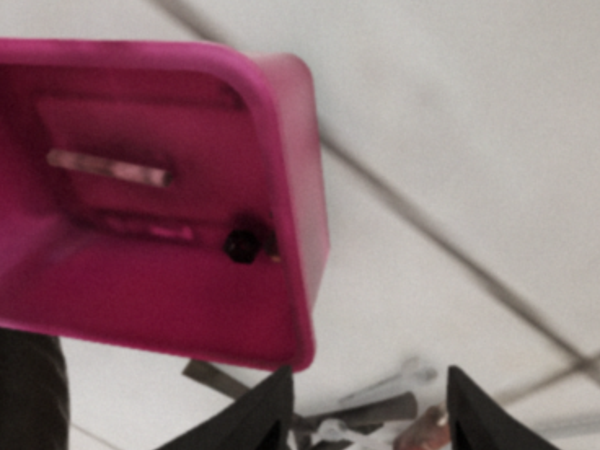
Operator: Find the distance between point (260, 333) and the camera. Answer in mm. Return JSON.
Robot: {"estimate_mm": 185}
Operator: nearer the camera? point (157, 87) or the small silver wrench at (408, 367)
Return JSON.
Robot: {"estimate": "point (157, 87)"}
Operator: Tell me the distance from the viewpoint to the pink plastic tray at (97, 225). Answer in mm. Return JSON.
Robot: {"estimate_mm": 258}
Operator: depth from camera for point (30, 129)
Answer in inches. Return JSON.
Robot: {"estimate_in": 9.1}
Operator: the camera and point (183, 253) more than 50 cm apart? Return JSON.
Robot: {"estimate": false}
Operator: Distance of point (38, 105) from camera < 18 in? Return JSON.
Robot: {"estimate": true}
